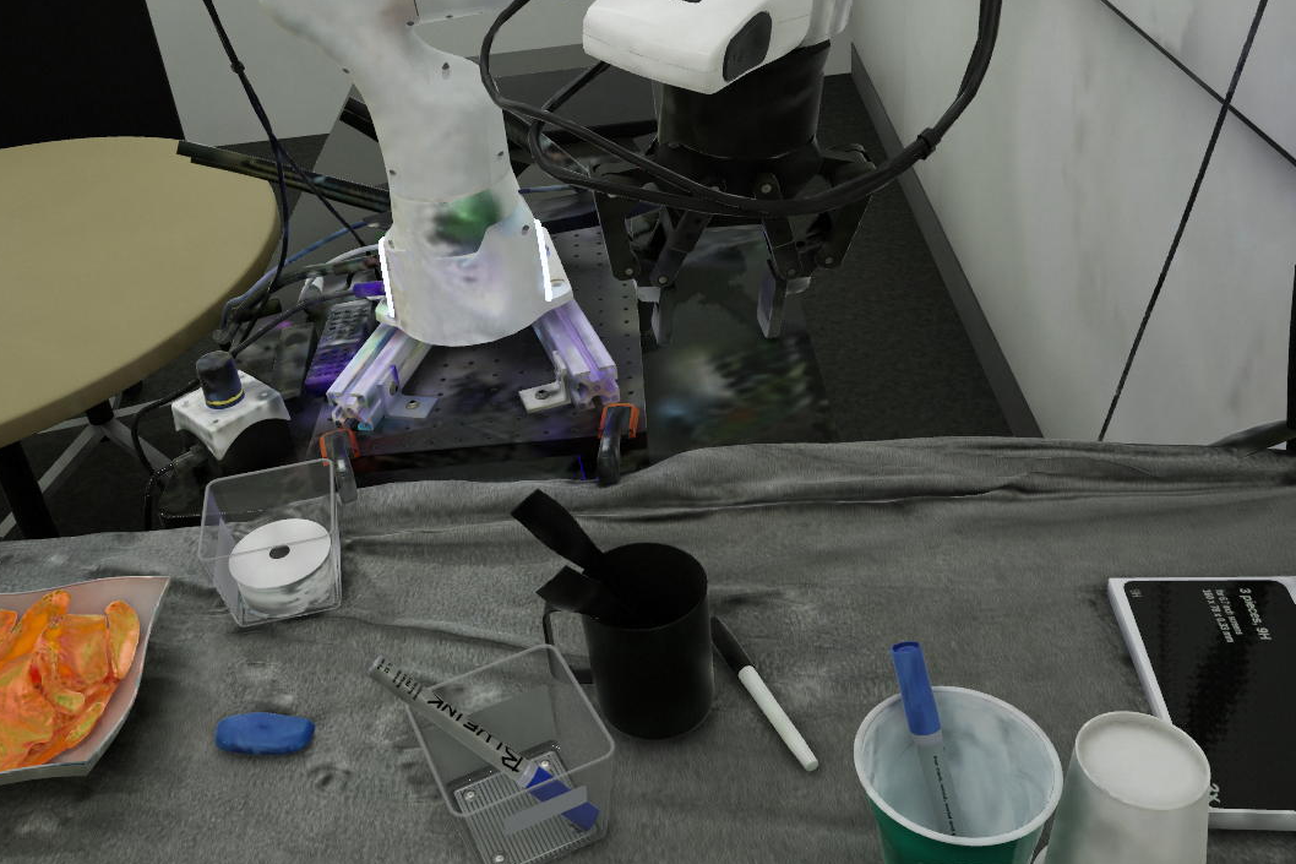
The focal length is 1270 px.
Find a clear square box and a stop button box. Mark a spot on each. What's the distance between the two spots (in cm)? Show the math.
Clear square box: at (240, 575), depth: about 93.7 cm
Stop button box: at (233, 430), depth: about 112.4 cm
Difference in the image plane: about 10.3 cm
Depth difference = 112.4 - 93.7 = 18.7 cm
Straight-line distance = sqrt(difference in the image plane^2 + depth difference^2) = sqrt(10.3^2 + 18.7^2) = 21.3 cm
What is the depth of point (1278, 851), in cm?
70.3
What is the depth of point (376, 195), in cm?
135.1
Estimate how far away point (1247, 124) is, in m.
1.228
